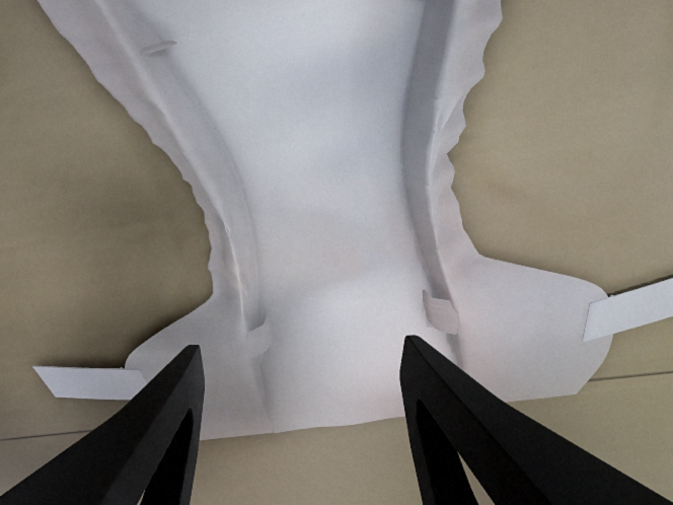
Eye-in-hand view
Figure out the distance from the fingertips to the point at (181, 251). Measure in m. No need to be exact.
Answer:
around 0.10 metres
Side offset from my fingertips to the point at (28, 62) (m)? No need to be exact.
Answer:
left by 0.09 metres
How much more must the gripper move forward for its fingers to be level with the point at (28, 62) (m)? No need to be exact.
Answer:
around 0.08 metres
As the gripper's camera sees it, which way, up or down, to aim at the point at (28, 62)?
Answer:
up
